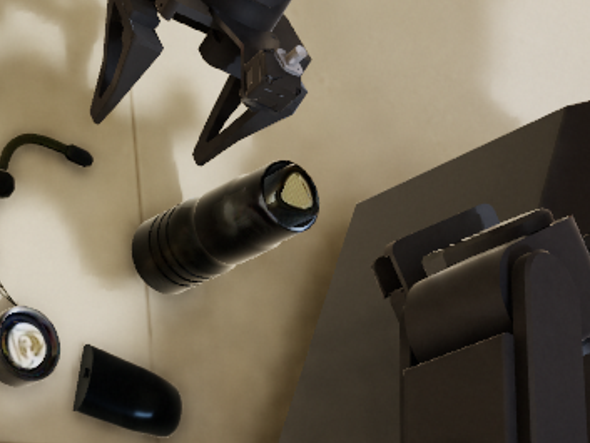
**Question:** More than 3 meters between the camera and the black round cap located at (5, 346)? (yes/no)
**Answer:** No

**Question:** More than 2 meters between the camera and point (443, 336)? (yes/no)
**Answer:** No

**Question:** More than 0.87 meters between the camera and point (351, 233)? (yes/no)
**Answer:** Yes

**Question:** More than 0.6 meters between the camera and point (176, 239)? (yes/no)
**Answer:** Yes

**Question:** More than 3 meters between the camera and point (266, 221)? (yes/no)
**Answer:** No

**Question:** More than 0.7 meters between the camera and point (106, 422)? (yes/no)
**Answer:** Yes

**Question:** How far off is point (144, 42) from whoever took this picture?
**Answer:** Maybe 1.22 meters.

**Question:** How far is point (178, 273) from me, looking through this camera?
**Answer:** Estimated at 1.39 meters.

